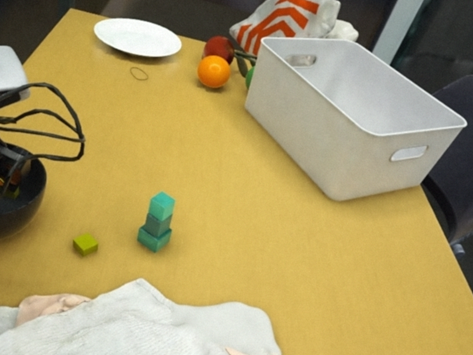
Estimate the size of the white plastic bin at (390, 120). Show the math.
Real size ≈ 43.8 cm
Edge pixels: (256, 59), (424, 177)
Size in the image = √((424 − 256)² + (177 − 59)²) = 205 px
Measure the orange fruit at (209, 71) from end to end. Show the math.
Real size ≈ 8.0 cm
Edge pixels: (197, 71), (230, 71)
Size in the image = 230 − 197 = 33 px
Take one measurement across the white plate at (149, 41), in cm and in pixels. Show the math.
Real size ≈ 22.5 cm
Edge pixels: (93, 29), (180, 46)
Size in the image = √((180 − 93)² + (46 − 29)²) = 89 px
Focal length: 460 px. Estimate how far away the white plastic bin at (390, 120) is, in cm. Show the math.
Depth = focal length × real size ÷ size in the image = 460 × 43.8 ÷ 205 = 98.3 cm
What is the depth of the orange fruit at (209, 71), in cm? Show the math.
Depth = focal length × real size ÷ size in the image = 460 × 8.0 ÷ 33 = 111.5 cm
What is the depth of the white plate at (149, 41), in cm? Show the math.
Depth = focal length × real size ÷ size in the image = 460 × 22.5 ÷ 89 = 116.3 cm
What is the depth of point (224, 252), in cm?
72.9
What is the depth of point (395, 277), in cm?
77.8
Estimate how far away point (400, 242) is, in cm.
85.1
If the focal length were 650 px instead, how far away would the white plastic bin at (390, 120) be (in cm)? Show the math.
Depth = focal length × real size ÷ size in the image = 650 × 43.8 ÷ 205 = 138.9 cm
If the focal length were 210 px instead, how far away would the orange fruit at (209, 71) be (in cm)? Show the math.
Depth = focal length × real size ÷ size in the image = 210 × 8.0 ÷ 33 = 50.9 cm
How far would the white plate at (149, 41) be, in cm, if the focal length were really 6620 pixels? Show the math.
Depth = focal length × real size ÷ size in the image = 6620 × 22.5 ÷ 89 = 1673.6 cm
